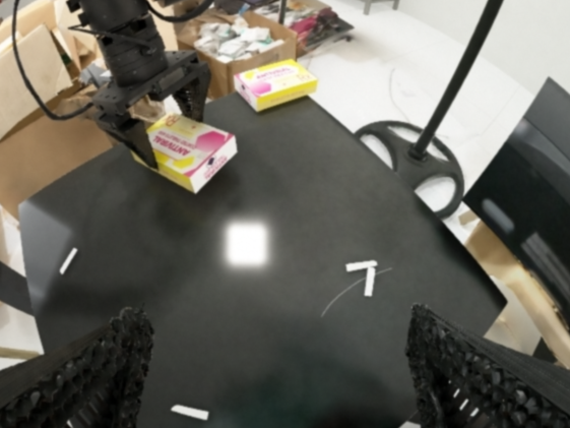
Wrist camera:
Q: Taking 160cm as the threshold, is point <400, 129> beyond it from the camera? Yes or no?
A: no
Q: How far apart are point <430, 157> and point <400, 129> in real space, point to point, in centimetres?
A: about 19.2cm
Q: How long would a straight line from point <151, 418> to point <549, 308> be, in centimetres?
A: about 50.5cm
